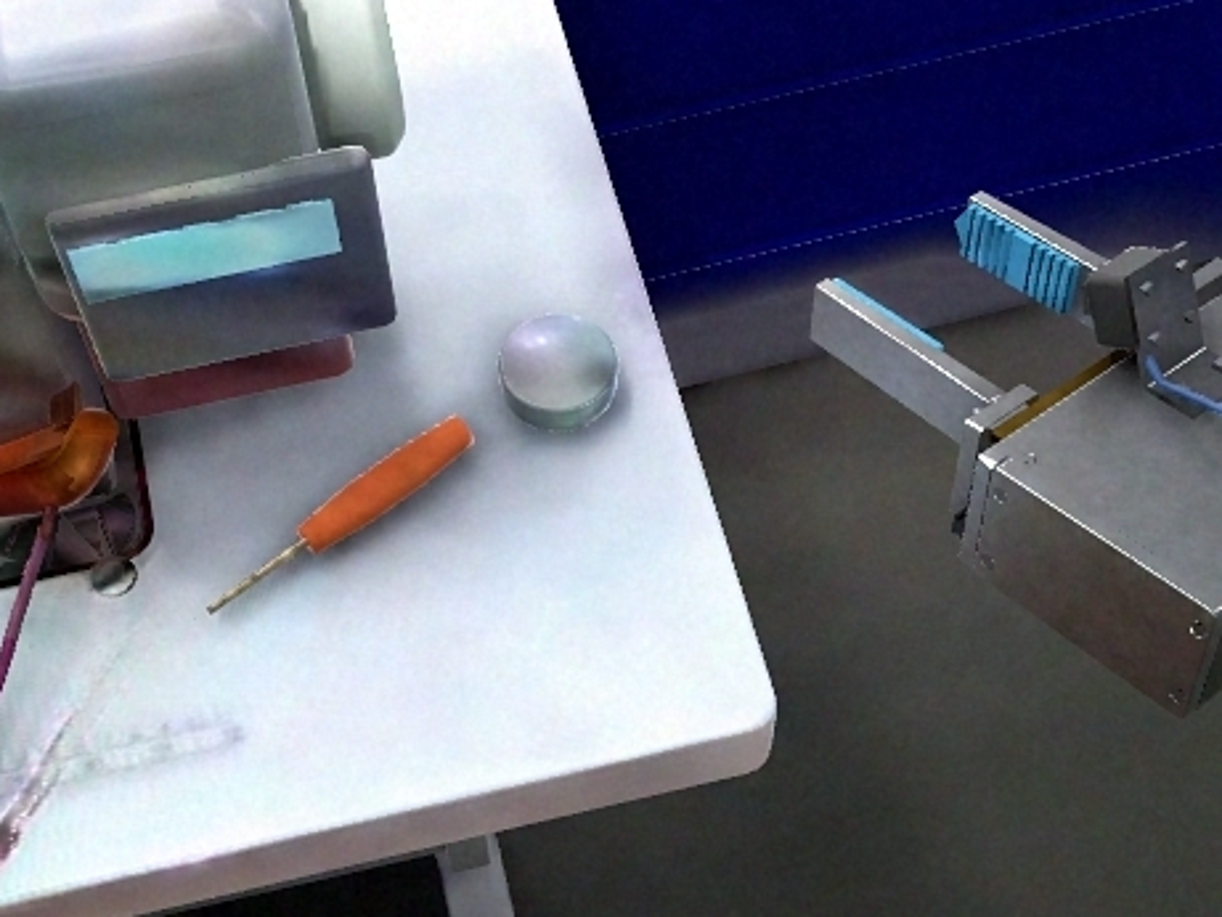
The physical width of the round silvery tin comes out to 4.5cm.
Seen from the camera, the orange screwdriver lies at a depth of 73.7cm.
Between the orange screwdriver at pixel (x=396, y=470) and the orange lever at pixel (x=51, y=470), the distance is 12.4cm.
